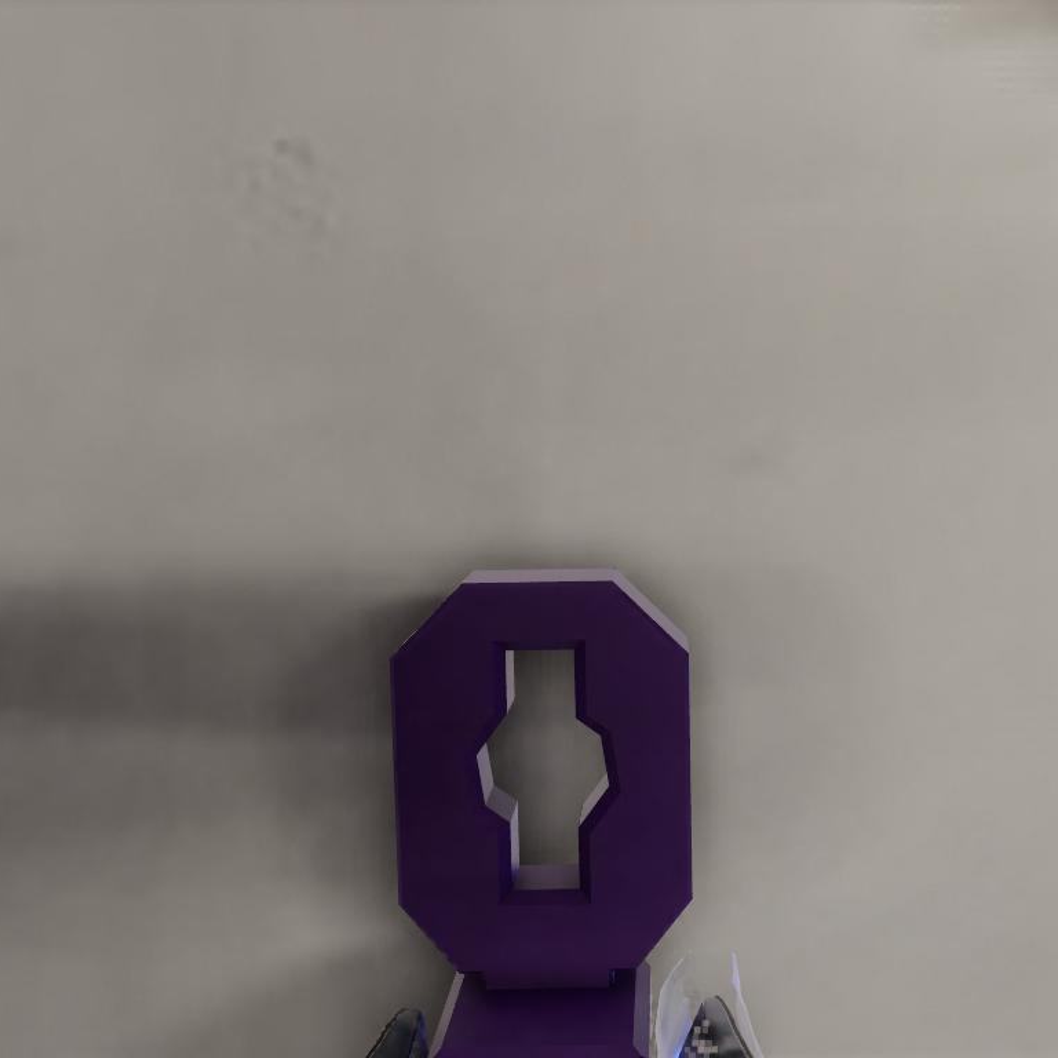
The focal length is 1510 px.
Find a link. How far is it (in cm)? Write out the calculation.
Location: (601, 918)
Edge pixels: (395, 816), (691, 811)
Span in pixels = √((691 − 395)² + (816 − 811)²) = 296 px
True span ≈ 2.0 cm
Distance = focal length × true span ÷ span in pixels = 1510 × 2.0 ÷ 296 = 10.2 cm
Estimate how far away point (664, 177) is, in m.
0.122
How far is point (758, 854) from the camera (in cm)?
13.0
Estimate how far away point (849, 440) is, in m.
0.125
